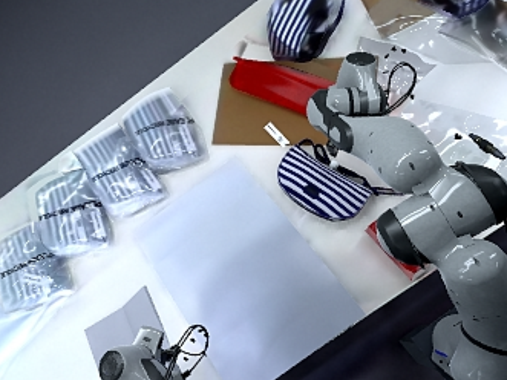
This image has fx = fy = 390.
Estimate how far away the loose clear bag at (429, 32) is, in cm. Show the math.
Actual size ≈ 43.4 cm
Endpoints: (373, 5), (488, 62)
Size in pixels = sqrt((488 - 373)^2 + (62 - 5)^2) = 128 px
Depth = focal length * actual size / size in pixels = 390 * 43.4 / 128 = 132.2 cm
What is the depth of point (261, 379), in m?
1.202
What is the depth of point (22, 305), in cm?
146.2
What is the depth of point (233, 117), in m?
1.469
